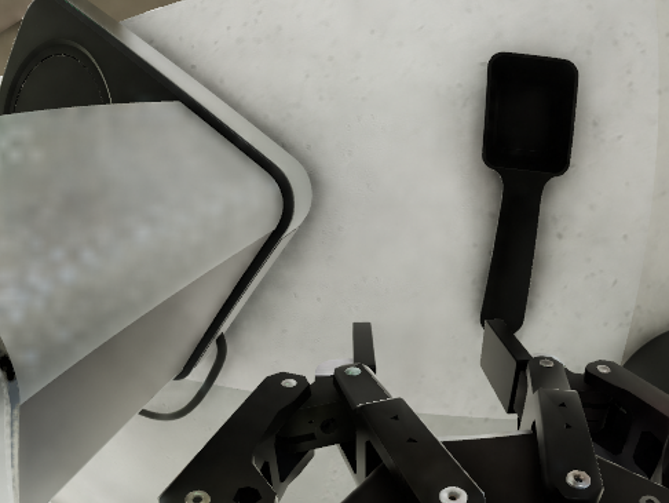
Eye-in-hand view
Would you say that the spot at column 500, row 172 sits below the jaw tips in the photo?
No
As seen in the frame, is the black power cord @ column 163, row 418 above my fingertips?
No
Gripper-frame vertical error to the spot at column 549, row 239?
Up by 31mm
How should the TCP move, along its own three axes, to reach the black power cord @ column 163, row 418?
Left by 181mm; down by 122mm; forward by 108mm
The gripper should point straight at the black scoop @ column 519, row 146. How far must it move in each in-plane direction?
Right by 56mm; up by 79mm
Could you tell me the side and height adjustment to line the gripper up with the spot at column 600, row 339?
Right by 119mm; down by 28mm
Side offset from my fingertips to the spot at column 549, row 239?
Right by 78mm
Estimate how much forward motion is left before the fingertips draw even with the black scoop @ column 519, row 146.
About 55mm
